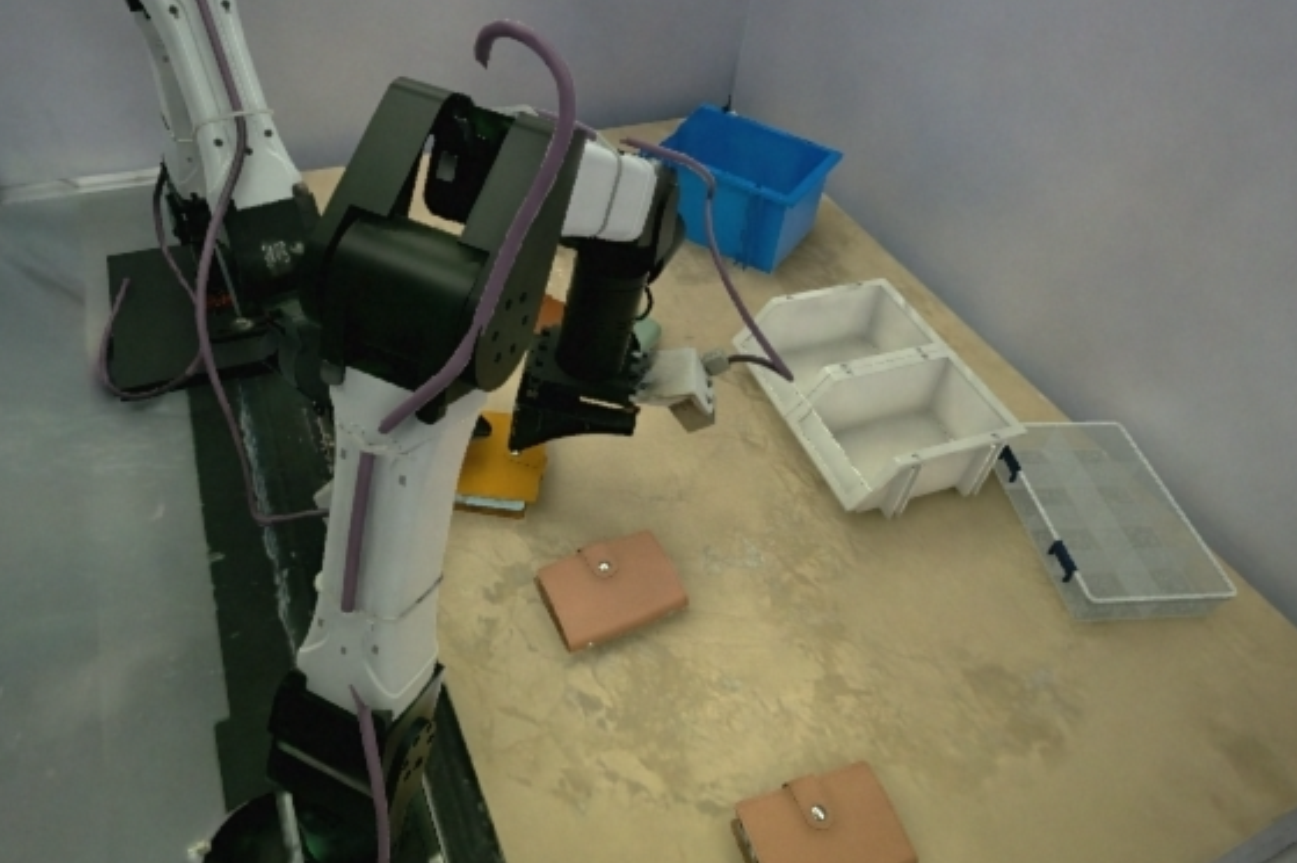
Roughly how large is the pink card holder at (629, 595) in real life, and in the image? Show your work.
Actual size ≈ 10.9 cm
Edges: (550, 613), (671, 561)
Size in the image = √((671 - 550)² + (613 - 561)²) = 132 px
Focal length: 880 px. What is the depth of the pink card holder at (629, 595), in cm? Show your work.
Distance from the camera = focal length × actual size / size in the image = 880 × 10.9 / 132 = 72.7 cm
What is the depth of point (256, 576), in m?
0.712
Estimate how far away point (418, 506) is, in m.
0.421
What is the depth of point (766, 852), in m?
0.574
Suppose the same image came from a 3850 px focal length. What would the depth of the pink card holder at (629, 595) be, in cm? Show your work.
Distance from the camera = focal length × actual size / size in the image = 3850 × 10.9 / 132 = 317.9 cm
